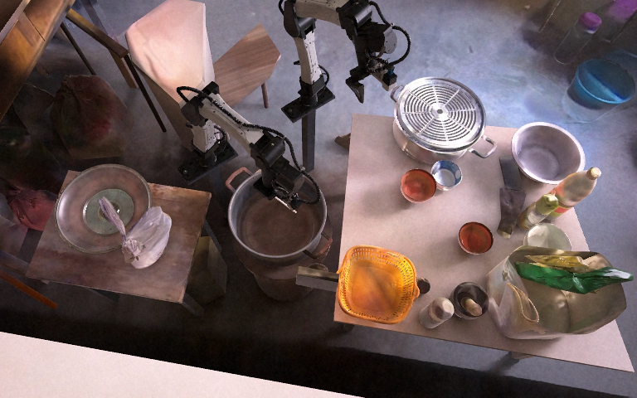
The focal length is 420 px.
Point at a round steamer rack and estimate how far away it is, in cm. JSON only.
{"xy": [444, 115], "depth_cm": 151.3}
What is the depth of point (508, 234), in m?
1.415
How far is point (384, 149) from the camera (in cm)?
156.7
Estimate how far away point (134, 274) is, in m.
1.354
